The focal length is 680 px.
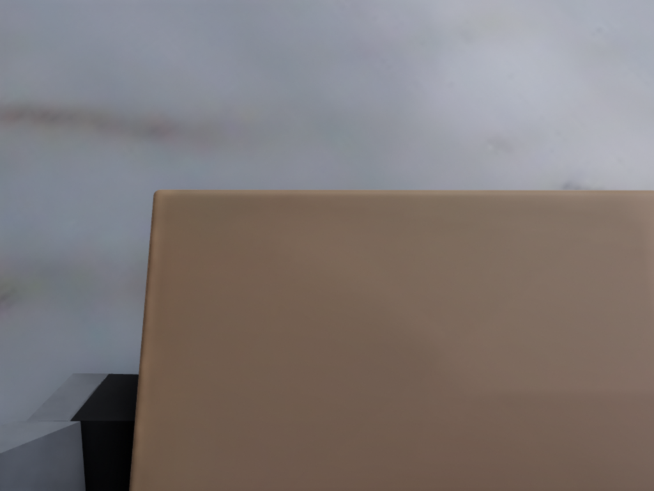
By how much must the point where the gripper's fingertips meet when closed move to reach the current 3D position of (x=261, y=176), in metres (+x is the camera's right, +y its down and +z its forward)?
(-0.027, -0.043, 0.080)

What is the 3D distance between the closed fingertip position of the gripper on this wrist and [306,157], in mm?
96

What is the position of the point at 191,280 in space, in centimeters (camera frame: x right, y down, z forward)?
(-1.5, 0.4, 7.5)

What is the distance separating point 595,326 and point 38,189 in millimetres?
146

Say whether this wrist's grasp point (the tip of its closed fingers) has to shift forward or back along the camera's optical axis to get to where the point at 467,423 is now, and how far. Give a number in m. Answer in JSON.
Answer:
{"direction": "back", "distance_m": 0.026}

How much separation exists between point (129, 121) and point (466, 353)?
0.442 feet

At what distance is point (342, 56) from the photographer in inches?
7.41

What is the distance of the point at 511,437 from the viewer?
7.0cm

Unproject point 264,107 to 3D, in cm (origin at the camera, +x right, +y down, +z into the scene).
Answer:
(-1.7, -3.7, 18.3)

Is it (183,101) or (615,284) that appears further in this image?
(183,101)

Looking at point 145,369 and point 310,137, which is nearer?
point 145,369

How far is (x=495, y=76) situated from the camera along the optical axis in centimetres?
18.7

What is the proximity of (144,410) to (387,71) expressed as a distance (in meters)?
0.14

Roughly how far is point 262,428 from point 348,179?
4.45 inches

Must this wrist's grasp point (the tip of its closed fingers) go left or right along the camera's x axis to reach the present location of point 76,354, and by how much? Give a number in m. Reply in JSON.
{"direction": "left", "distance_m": 0.070}

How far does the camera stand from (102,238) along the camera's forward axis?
0.558 ft

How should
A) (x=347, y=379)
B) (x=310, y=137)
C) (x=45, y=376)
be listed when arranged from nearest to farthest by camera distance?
(x=347, y=379), (x=45, y=376), (x=310, y=137)

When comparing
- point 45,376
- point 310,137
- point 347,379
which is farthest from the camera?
point 310,137

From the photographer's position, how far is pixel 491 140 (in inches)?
7.12

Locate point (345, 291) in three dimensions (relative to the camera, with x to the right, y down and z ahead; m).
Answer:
(0.002, 0.005, 0.075)

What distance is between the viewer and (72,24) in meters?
0.19

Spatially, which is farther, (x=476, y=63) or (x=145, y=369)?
(x=476, y=63)

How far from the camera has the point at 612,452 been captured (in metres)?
0.07

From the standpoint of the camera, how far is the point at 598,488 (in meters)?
0.07

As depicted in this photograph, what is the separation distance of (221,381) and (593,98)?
0.498ft

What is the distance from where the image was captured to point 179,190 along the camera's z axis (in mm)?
79
